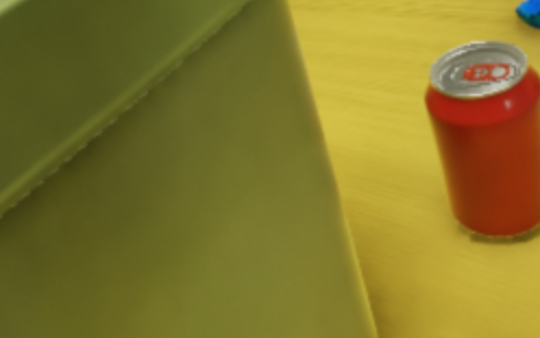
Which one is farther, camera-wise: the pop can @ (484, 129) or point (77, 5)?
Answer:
the pop can @ (484, 129)
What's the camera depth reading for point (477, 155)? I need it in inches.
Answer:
15.0 in
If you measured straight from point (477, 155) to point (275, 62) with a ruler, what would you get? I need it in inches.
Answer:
6.9 in
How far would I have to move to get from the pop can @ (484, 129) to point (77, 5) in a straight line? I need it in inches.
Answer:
10.0 in
